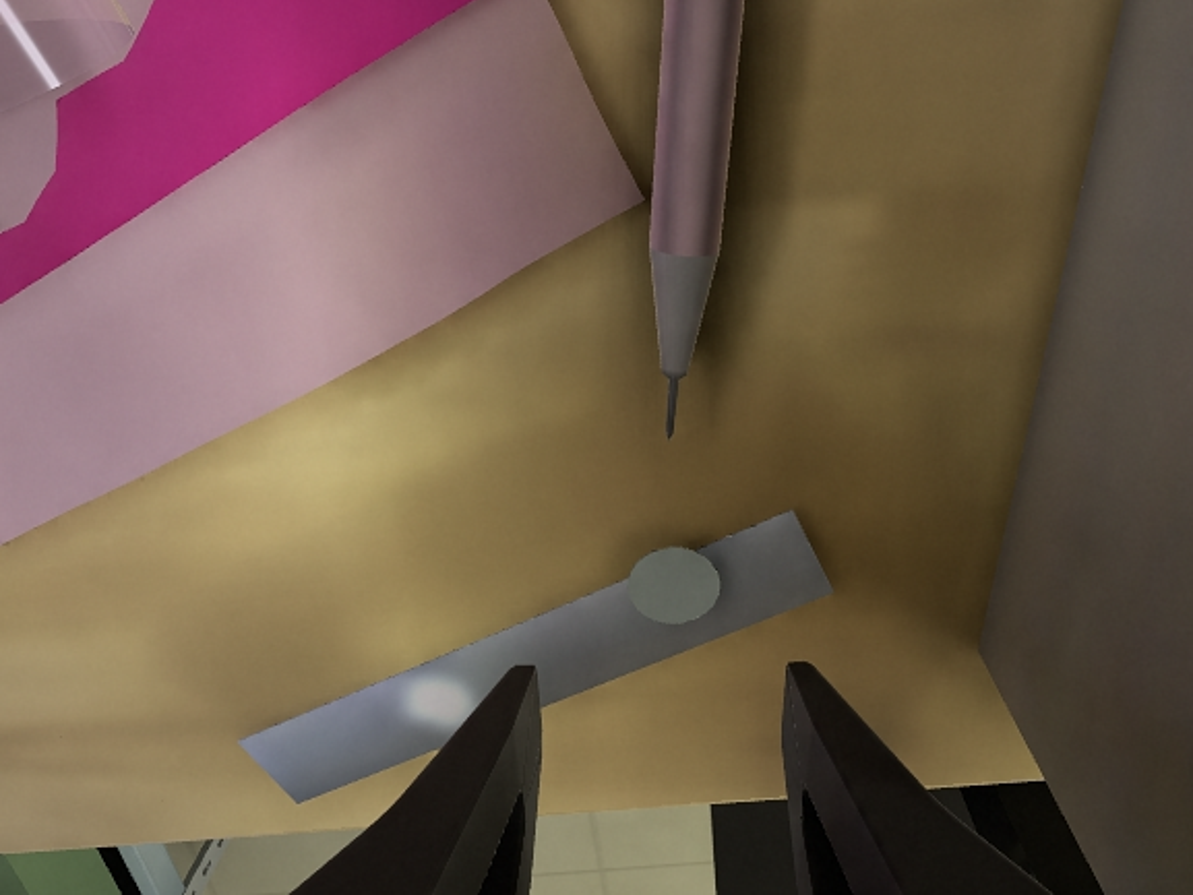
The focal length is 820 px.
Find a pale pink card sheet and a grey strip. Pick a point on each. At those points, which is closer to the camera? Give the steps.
Pale pink card sheet: pixel (135, 387), depth ~ 12.8 cm
Grey strip: pixel (588, 641), depth ~ 14.9 cm
Compare the depths: 12.8 < 14.9
Closer to the camera: pale pink card sheet
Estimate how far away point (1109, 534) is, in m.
0.110
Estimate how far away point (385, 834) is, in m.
0.068
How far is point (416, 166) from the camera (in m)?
0.115
